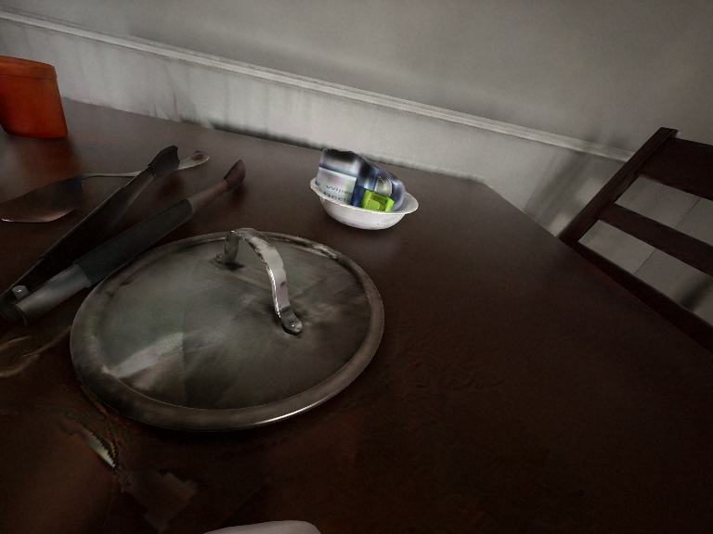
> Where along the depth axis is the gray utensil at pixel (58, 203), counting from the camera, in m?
about 0.254 metres
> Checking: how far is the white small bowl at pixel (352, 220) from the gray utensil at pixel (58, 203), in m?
about 0.269 metres
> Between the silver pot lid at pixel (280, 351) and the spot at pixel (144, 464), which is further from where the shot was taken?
the silver pot lid at pixel (280, 351)
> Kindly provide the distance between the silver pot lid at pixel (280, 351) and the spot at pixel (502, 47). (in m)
about 0.727 metres
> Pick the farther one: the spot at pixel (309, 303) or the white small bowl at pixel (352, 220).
the white small bowl at pixel (352, 220)
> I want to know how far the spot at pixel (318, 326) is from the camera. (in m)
about 0.188 metres
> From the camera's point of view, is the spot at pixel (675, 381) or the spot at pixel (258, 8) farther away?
the spot at pixel (258, 8)
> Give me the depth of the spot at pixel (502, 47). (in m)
about 0.578 metres
